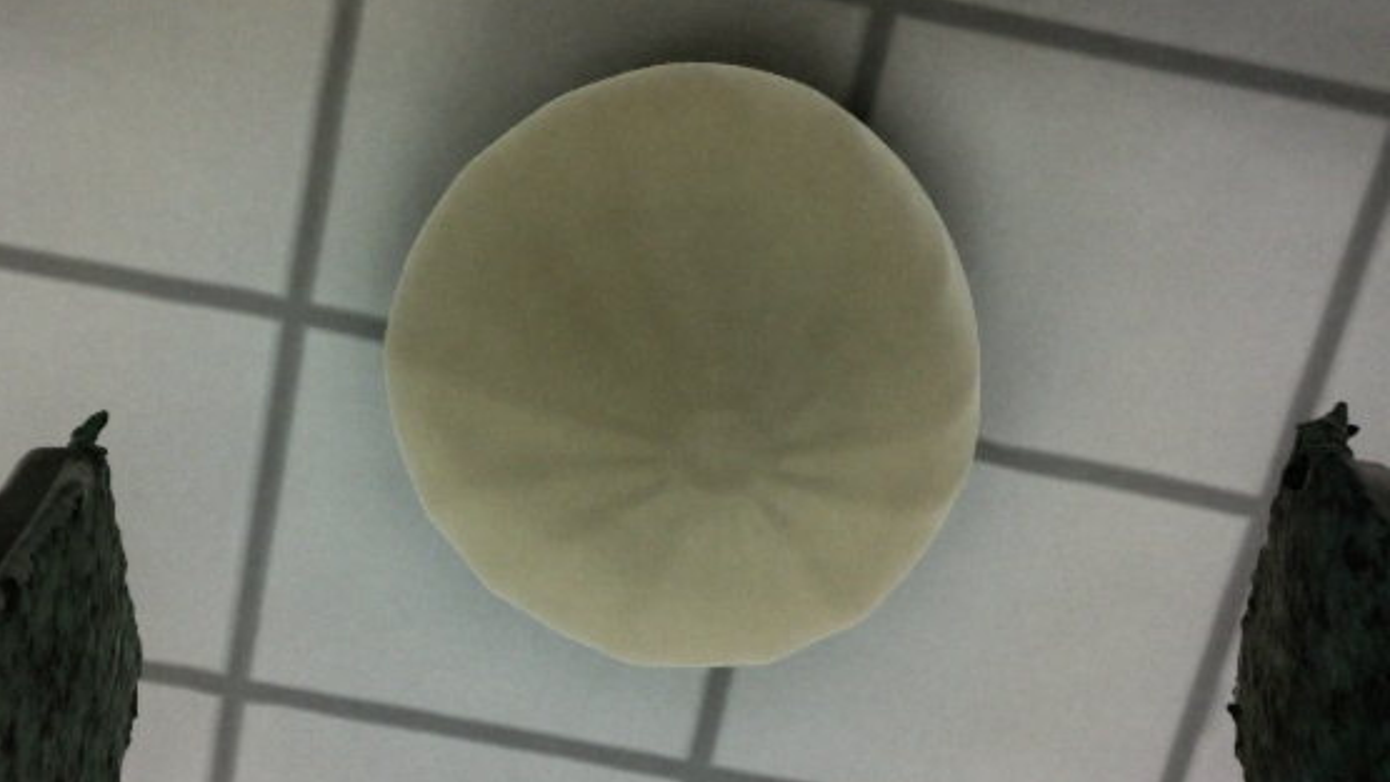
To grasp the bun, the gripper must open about 4.8cm.
